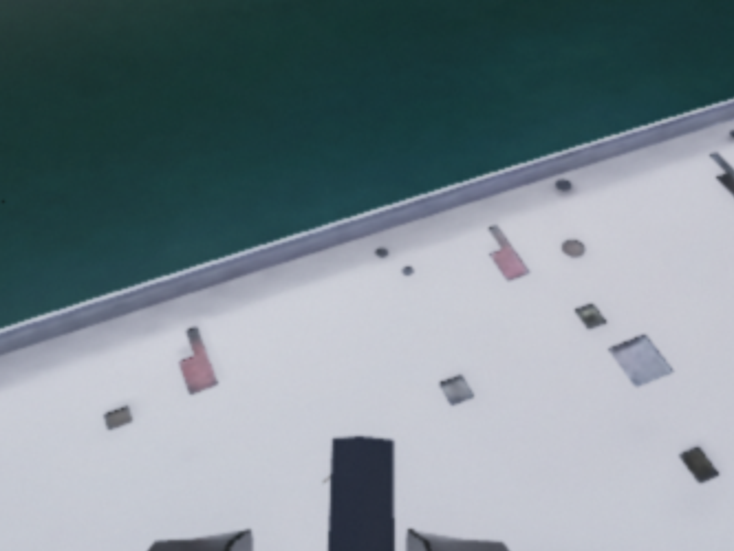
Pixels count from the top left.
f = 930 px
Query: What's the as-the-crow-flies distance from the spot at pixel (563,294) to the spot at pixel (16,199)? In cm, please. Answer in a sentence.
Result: The actual distance between the spot at pixel (563,294) and the spot at pixel (16,199) is close to 26 cm.
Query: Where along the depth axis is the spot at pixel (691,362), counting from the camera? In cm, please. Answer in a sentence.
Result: From the lens, the spot at pixel (691,362) is about 26 cm away.
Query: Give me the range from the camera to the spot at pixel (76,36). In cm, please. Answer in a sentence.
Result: Relative to the camera, the spot at pixel (76,36) sits at a depth of 50 cm.
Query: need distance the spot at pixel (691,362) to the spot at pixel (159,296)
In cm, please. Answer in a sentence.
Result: The spot at pixel (691,362) and the spot at pixel (159,296) are 15 cm apart.
